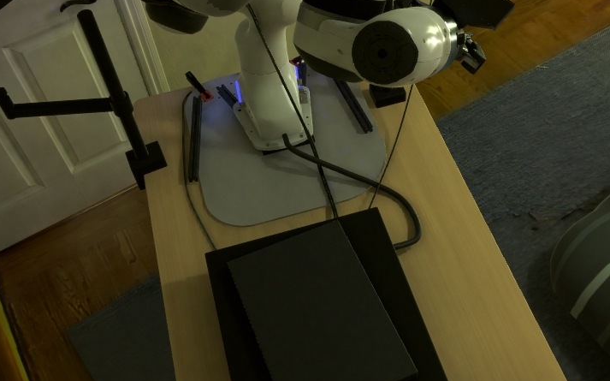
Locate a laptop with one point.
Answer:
(343, 324)

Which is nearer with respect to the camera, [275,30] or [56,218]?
[275,30]

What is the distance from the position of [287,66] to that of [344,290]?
566 mm

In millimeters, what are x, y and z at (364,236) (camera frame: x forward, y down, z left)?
(1396, 90, -114)

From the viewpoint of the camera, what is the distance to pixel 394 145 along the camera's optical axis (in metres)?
1.610

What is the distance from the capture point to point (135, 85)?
2.434m

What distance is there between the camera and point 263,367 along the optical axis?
125.4cm

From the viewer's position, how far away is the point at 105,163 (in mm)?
2608

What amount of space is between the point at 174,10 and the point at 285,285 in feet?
1.723

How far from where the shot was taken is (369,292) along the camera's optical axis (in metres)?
1.297

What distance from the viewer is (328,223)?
139.4cm

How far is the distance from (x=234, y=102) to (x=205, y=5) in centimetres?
77.0

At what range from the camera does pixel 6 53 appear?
6.900 ft

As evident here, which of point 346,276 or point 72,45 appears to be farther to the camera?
point 72,45

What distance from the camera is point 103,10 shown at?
2.171 meters

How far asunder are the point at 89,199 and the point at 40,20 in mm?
799

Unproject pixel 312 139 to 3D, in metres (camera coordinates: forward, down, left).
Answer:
(1.652, -0.118, -0.018)

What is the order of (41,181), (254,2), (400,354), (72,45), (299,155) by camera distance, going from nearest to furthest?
1. (400,354)
2. (254,2)
3. (299,155)
4. (72,45)
5. (41,181)
